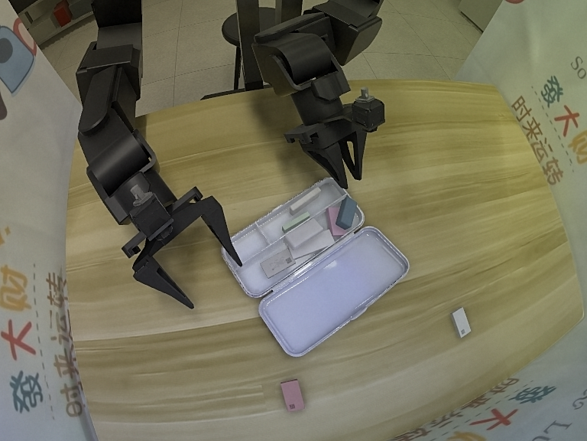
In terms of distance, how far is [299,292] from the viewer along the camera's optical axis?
36.6 cm

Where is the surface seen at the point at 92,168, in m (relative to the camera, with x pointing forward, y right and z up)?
(0.233, -0.205, 0.054)

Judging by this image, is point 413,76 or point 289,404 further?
point 413,76

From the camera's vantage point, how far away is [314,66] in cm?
29.6

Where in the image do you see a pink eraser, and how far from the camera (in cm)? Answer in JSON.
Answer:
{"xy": [292, 404], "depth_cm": 31.8}

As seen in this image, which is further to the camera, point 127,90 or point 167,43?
point 167,43

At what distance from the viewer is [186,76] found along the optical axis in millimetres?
1442

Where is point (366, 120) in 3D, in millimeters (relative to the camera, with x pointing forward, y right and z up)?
(256, 71, 97)

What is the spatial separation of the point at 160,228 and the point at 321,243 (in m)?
0.234

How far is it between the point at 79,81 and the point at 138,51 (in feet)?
0.387

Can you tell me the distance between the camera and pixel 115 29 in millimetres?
349

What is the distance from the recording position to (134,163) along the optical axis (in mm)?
256

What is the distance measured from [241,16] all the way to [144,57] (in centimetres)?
153.9

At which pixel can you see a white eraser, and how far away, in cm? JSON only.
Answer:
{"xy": [282, 259], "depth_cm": 37.7}

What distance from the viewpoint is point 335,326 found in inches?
13.12

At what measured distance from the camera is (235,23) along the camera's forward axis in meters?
0.970

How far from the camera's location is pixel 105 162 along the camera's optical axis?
238mm

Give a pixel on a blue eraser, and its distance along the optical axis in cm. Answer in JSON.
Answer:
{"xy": [345, 208], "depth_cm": 38.6}

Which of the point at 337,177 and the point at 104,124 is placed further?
the point at 337,177

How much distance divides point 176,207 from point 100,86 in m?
0.222
